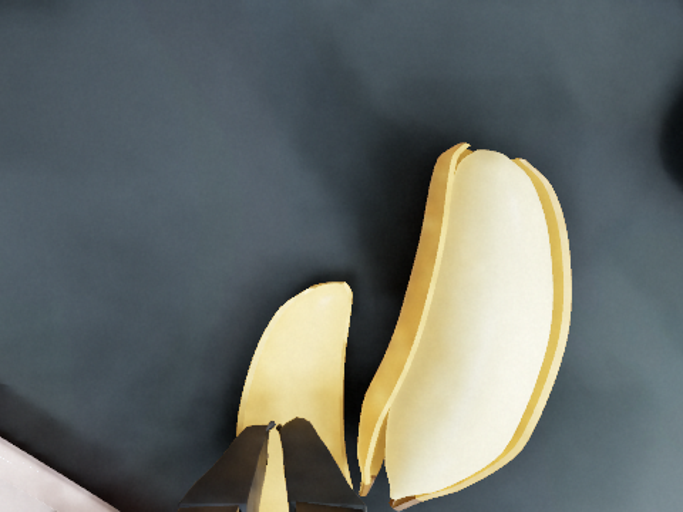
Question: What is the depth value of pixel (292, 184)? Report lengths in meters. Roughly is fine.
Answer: ~0.11 m

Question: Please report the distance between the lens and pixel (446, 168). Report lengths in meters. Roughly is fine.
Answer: ~0.10 m

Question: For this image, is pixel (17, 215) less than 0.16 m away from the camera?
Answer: Yes

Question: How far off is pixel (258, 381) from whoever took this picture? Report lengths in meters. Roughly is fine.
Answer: ~0.11 m

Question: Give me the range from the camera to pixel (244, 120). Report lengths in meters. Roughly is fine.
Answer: ~0.11 m

